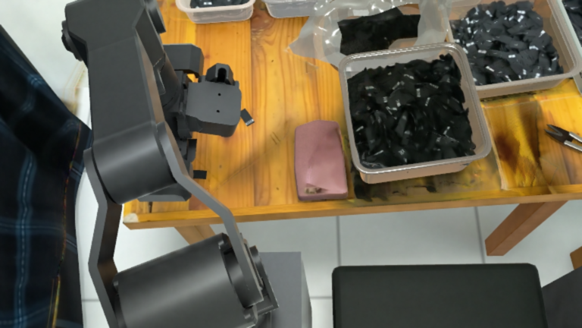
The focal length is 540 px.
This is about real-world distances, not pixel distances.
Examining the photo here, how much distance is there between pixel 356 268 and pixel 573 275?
317mm

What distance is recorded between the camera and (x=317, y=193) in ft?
2.303

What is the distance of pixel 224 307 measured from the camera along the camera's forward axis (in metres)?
0.293

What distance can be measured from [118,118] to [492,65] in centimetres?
58.3

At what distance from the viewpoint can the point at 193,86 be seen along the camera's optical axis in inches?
22.53

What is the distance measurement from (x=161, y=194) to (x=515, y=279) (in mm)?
586

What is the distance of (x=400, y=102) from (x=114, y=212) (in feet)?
1.546

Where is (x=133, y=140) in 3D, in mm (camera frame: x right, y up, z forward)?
(-88, 13, 305)

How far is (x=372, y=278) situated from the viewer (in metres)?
0.870

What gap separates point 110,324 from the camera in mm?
298

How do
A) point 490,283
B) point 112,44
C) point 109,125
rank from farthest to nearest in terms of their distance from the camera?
point 490,283
point 112,44
point 109,125

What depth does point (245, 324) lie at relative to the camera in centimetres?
30.3

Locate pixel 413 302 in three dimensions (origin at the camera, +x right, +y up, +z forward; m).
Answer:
(0.191, -0.216, 0.851)

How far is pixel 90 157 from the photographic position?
30.6 cm

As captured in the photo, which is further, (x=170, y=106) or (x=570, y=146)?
(x=570, y=146)

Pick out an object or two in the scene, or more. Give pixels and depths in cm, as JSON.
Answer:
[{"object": "thread nippers", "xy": [561, 137], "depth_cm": 72.4}, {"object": "pink block", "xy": [315, 146], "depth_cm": 72.6}, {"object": "clear tub", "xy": [407, 54], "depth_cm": 72.2}]

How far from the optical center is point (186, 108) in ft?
1.840

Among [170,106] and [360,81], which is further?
[360,81]
